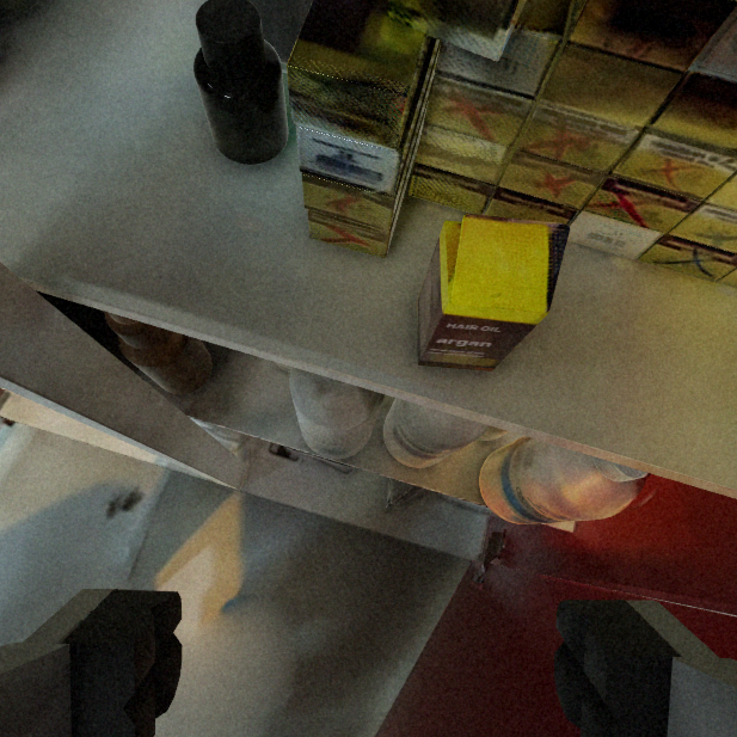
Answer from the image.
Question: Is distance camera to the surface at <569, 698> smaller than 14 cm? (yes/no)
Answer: yes

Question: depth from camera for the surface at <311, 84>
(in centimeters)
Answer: 19.7 cm

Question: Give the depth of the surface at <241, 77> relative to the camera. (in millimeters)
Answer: 261 mm

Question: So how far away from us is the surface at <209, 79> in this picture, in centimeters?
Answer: 26.4 cm

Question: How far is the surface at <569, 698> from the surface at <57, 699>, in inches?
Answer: 2.8 in

